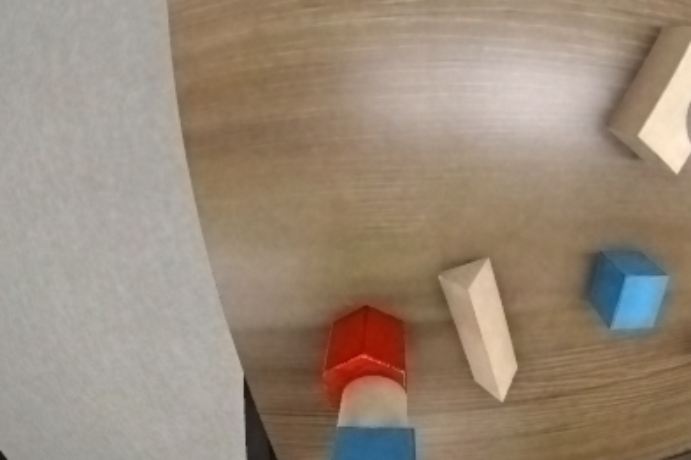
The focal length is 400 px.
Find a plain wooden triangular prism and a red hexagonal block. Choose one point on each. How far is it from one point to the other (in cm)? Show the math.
Plain wooden triangular prism: at (476, 288), depth ≈ 17.6 cm
Red hexagonal block: at (360, 355), depth ≈ 16.6 cm
Gap in the image plane ≈ 5.8 cm
Depth gap = 17.6 - 16.6 = 1.0 cm
Distance = sqrt(gap in the image plane^2 + depth gap^2) = sqrt(5.8^2 + 1.0^2) = 5.9 cm
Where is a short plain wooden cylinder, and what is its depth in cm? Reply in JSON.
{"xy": [386, 399], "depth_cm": 15.8}
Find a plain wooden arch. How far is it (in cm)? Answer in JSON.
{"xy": [644, 111], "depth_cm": 13.3}
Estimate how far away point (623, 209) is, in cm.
17.6
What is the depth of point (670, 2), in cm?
12.9
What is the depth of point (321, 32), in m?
0.15
